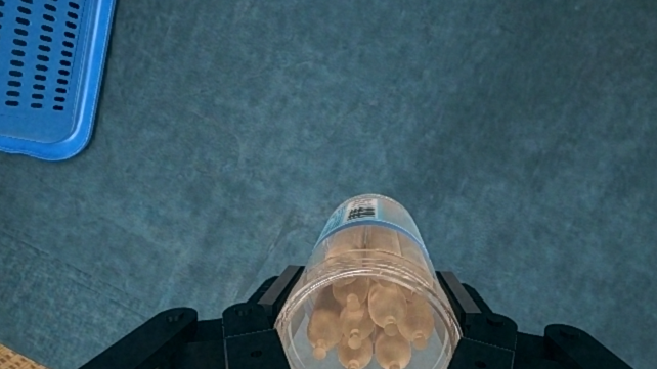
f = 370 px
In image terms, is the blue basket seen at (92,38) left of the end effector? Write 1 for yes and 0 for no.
1
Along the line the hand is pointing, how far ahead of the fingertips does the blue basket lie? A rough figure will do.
Approx. 7 inches.
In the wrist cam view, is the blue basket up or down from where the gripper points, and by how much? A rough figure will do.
Up by 6 inches.
